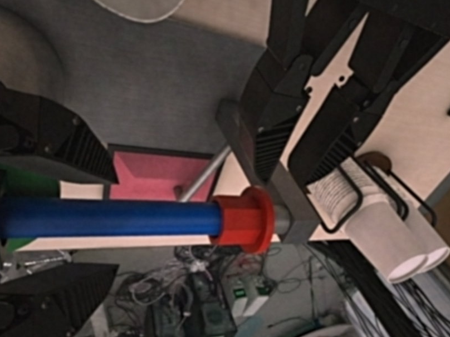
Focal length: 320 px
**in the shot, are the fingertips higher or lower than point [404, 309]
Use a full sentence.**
In the shot, the fingertips appear higher than point [404, 309].

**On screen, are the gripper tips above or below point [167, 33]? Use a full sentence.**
The gripper tips appear below point [167, 33] in the image.

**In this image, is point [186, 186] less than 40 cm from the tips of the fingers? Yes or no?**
yes

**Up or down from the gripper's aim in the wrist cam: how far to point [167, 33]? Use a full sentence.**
Seen from the wrist camera, point [167, 33] sits off the gripper axis vertically, at 17.7 cm up.

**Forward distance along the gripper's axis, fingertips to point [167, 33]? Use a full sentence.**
The fingertips would draw even with point [167, 33] after a forward move of 11.2 cm.

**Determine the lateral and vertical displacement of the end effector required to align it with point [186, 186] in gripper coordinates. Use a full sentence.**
In the gripper's frame, pointing the fingers straight at point [186, 186] calls for a shift of 1.5 cm left and 4.7 cm up.

